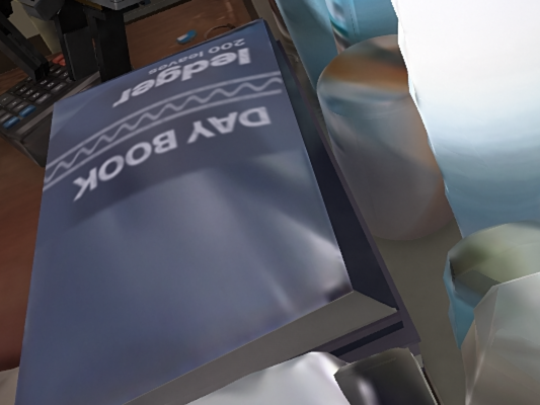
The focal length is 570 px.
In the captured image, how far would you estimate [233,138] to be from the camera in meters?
0.310

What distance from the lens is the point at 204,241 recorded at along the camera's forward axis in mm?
263

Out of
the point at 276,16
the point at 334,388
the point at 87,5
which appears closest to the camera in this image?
the point at 334,388

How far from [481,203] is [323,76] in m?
0.111

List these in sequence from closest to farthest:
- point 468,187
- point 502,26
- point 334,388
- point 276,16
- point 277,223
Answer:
point 502,26, point 334,388, point 468,187, point 277,223, point 276,16

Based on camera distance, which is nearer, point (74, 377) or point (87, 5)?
point (74, 377)

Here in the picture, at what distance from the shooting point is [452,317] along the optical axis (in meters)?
0.210

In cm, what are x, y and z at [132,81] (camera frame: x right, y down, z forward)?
(-9.5, -8.3, 38.9)

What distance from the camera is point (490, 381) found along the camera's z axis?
114 millimetres

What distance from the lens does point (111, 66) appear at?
1.641 feet

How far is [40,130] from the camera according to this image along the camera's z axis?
0.501m

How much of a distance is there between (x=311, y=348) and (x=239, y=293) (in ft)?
0.123

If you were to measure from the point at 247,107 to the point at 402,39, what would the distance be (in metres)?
0.152

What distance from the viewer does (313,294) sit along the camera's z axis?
8.93 inches

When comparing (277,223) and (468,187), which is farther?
(277,223)

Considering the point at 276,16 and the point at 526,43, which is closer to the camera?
the point at 526,43

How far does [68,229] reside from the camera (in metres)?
0.301

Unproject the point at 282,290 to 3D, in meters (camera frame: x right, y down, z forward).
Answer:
(0.005, 0.036, 0.233)

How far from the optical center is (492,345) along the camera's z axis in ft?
0.349

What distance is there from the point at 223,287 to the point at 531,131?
0.135 m

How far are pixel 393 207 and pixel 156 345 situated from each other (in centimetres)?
15.0

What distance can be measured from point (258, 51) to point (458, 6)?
0.736ft

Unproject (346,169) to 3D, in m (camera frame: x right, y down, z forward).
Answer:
(0.042, -0.018, 0.310)
